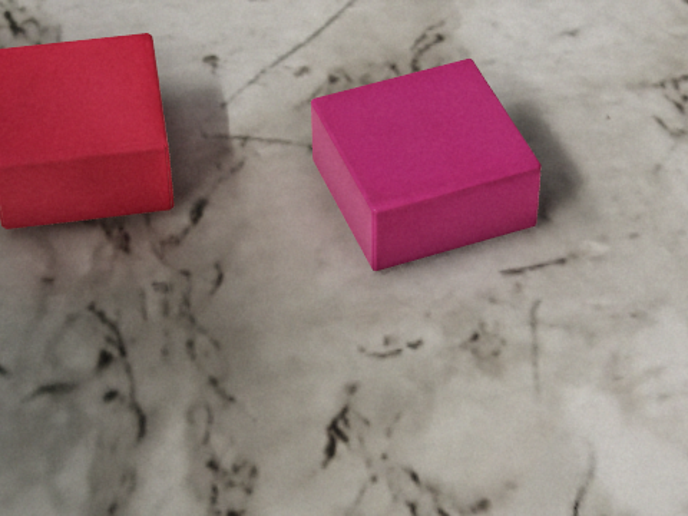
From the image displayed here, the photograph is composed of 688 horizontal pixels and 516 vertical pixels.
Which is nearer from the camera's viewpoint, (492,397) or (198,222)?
(492,397)

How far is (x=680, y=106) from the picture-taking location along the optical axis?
368 millimetres

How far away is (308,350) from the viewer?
0.329m

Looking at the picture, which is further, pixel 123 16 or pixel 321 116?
pixel 123 16

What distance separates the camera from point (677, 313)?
0.333m

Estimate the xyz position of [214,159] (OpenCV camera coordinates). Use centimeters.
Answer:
(-2.3, -1.7, 36.0)

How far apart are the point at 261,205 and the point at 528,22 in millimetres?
69

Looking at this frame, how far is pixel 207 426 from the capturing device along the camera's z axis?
318 mm

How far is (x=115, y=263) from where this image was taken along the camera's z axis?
0.343m

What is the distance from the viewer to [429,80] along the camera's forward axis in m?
0.351

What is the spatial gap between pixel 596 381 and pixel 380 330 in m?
0.036

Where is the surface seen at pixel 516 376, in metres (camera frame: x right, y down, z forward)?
(0.027, 0.019, 0.324)

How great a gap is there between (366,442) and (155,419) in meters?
0.033

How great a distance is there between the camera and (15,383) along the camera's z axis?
0.325 m

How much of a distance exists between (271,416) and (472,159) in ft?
0.181

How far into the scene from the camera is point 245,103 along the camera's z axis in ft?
1.216

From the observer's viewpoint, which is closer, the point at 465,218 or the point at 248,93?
the point at 465,218
